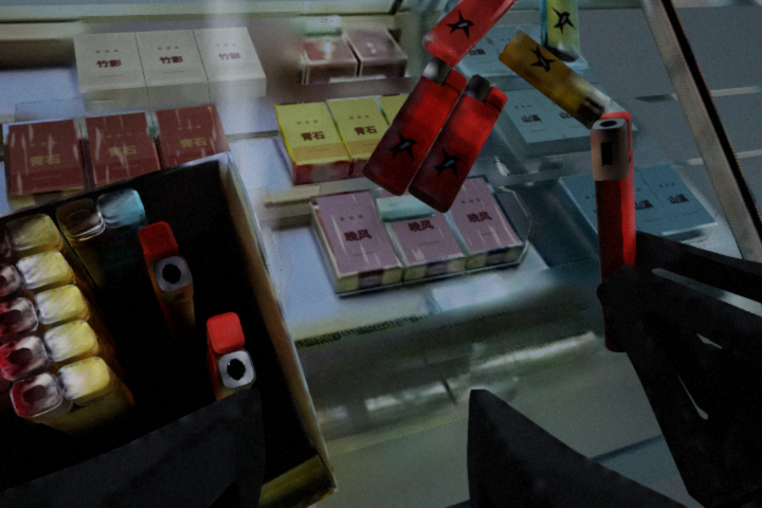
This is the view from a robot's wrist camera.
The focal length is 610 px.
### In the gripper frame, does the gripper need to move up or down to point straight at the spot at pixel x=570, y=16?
It's up.

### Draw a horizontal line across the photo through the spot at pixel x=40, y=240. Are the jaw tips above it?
No.

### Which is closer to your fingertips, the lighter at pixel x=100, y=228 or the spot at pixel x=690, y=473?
closer: the lighter at pixel x=100, y=228

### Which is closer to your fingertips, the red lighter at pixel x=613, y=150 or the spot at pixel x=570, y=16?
closer: the red lighter at pixel x=613, y=150

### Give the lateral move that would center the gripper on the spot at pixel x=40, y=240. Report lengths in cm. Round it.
Roughly 10 cm to the left.

